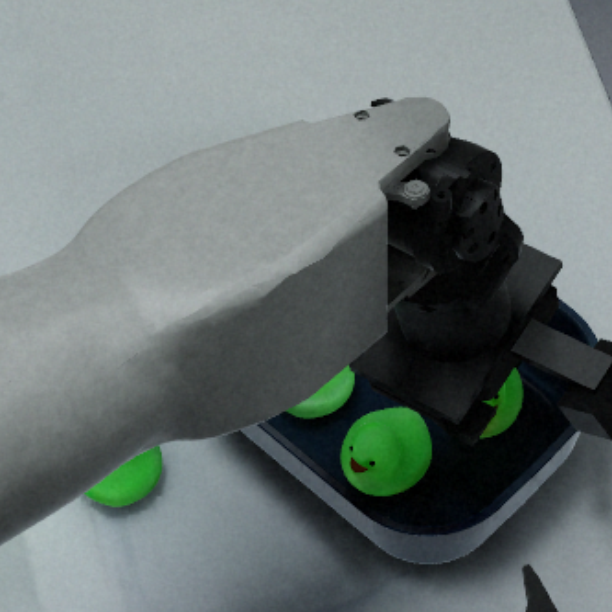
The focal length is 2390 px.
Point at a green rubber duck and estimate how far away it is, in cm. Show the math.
Location: (377, 453)
Opposite edges: (342, 463), (431, 441)
Span in pixels = √((431 - 342)² + (463 - 441)²) = 92 px
Physical span ≈ 5.0 cm
Distance = focal length × physical span / span in pixels = 2390 × 5.0 / 92 = 129.9 cm
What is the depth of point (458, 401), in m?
1.19
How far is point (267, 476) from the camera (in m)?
1.31
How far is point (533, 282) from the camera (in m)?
1.21
